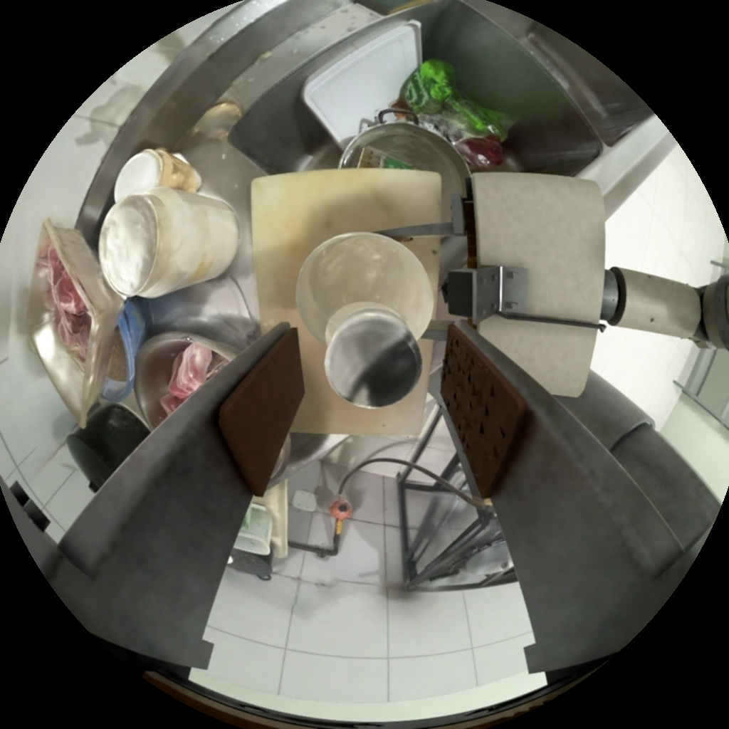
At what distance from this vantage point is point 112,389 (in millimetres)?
311

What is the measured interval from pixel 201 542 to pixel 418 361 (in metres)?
0.07

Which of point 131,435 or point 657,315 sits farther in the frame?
point 131,435

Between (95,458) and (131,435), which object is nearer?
(95,458)

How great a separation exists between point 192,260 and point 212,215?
0.06 metres

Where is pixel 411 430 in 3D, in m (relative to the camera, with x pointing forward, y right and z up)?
(0.392, 0.072, -0.101)

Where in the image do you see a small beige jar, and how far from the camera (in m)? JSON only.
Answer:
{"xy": [186, 179], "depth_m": 0.230}

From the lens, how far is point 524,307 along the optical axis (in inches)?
5.31

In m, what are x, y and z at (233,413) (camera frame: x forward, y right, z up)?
(0.041, -0.022, -0.008)

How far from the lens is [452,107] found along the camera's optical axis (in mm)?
331

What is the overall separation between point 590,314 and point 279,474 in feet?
1.27

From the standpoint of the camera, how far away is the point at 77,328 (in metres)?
0.19

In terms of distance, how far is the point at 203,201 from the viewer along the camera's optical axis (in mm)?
208

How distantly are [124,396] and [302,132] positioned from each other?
555 millimetres

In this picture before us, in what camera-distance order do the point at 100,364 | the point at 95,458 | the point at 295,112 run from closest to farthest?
1. the point at 100,364
2. the point at 295,112
3. the point at 95,458

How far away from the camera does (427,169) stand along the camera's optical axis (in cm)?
40.5

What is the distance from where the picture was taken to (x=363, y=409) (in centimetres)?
37.8

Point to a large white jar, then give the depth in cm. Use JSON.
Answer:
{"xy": [208, 238], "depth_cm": 21.9}

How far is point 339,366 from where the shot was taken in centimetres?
7.8

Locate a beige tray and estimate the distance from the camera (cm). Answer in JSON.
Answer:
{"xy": [109, 310], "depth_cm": 19.0}
